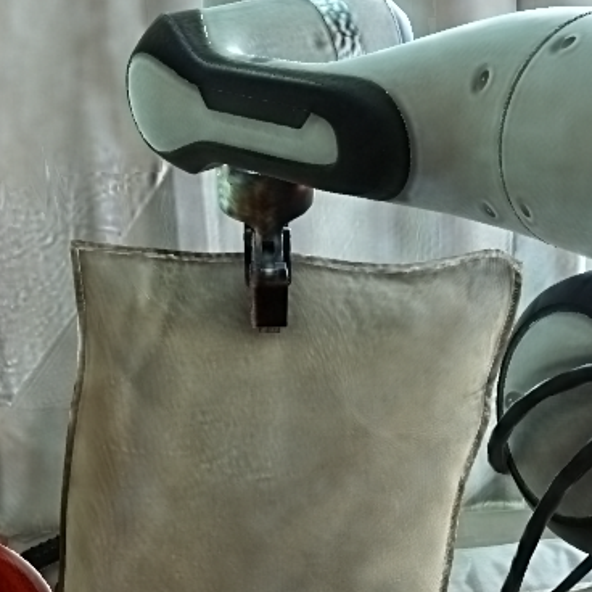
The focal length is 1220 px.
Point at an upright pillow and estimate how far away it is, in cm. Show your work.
Pixel: (287, 533)
Edge pixels: (61, 507), (456, 527)
Span in pixels = sqrt((456 - 61)^2 + (527 - 507)^2) = 396 px
True span: about 33.4 cm
Distance = focal length * true span / span in pixels = 1220 * 33.4 / 396 = 102.9 cm
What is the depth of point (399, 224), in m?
1.43
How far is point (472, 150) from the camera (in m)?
0.55
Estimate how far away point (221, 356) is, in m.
0.95
